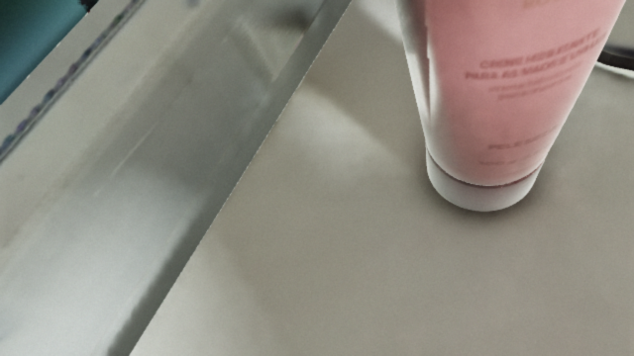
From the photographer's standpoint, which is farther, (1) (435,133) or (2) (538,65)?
(1) (435,133)

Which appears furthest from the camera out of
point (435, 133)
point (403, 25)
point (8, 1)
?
point (435, 133)

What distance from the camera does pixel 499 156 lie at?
0.372 feet

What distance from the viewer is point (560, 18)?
0.08 metres

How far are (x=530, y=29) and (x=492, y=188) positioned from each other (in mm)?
57

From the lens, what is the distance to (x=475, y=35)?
0.09 metres

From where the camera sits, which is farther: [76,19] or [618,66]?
[618,66]

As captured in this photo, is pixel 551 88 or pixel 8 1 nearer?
pixel 8 1

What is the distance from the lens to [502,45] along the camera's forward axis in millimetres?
86

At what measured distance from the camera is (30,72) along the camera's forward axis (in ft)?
0.25

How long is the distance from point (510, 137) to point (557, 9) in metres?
0.04

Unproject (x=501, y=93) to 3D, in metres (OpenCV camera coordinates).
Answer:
(0.042, -0.019, 0.095)

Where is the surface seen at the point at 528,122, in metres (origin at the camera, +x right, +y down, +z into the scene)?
(0.051, -0.014, 0.102)

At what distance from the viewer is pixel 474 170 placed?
122 millimetres

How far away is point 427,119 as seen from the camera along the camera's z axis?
115 mm

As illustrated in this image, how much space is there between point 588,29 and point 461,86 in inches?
1.03

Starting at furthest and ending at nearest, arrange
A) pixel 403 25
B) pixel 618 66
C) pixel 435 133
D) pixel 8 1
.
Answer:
pixel 618 66 → pixel 435 133 → pixel 403 25 → pixel 8 1

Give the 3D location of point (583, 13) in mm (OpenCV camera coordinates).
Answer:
(52, -32, 81)

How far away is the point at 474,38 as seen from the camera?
85 millimetres

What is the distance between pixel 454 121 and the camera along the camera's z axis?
0.351 ft
